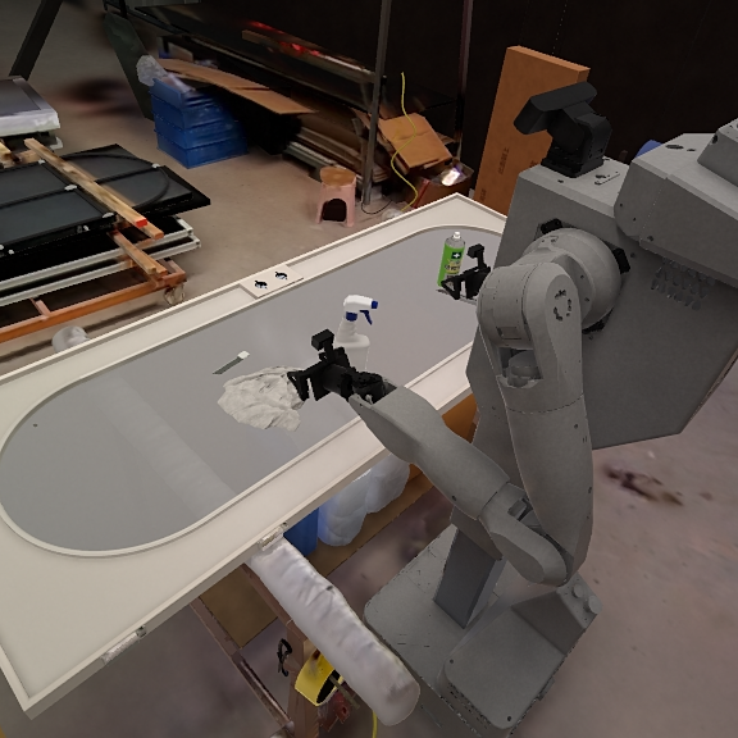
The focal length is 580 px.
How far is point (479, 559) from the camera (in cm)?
146.5
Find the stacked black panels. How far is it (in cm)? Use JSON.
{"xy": [71, 233], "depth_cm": 266.8}
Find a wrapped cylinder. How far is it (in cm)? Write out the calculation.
Position in the image: (326, 607)
Endpoints: (316, 647), (355, 613)
Size in the image = √((355 - 316)² + (647 - 613)²) = 52 px
Real size ≈ 8.9 cm
Distance from the camera = focal length · real size / size in the image = 580 · 8.9 / 52 = 99.3 cm
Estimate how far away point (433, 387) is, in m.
1.53
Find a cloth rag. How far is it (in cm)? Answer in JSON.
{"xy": [269, 391], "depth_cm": 140.9}
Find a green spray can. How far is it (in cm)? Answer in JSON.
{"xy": [452, 258], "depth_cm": 180.9}
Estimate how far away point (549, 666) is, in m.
1.42
